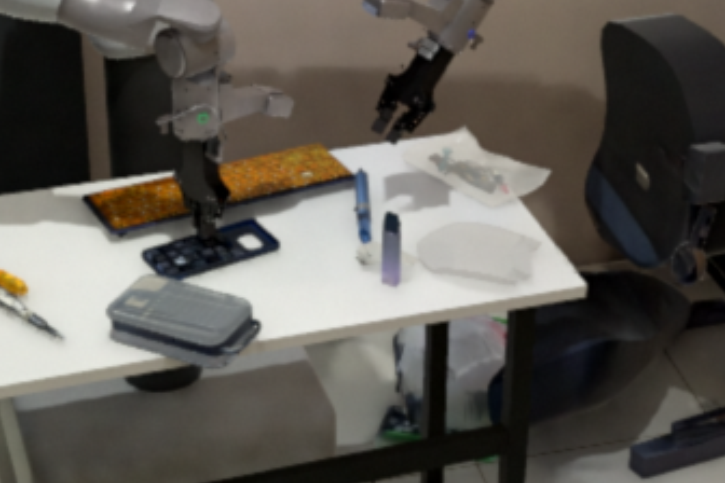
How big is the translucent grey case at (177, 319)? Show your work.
Actual span ≈ 18.0 cm
Opposite edges: (112, 301), (252, 340)
Apparent span = √((252 − 112)² + (340 − 301)²) = 145 px
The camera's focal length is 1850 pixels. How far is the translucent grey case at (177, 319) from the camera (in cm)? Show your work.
Distance = focal length × actual span ÷ apparent span = 1850 × 18.0 ÷ 145 = 229.7 cm
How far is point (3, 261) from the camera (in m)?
2.40
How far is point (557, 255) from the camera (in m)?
2.51
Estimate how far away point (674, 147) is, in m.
3.06
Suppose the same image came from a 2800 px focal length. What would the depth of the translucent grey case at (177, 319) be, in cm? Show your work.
Distance = focal length × actual span ÷ apparent span = 2800 × 18.0 ÷ 145 = 347.6 cm
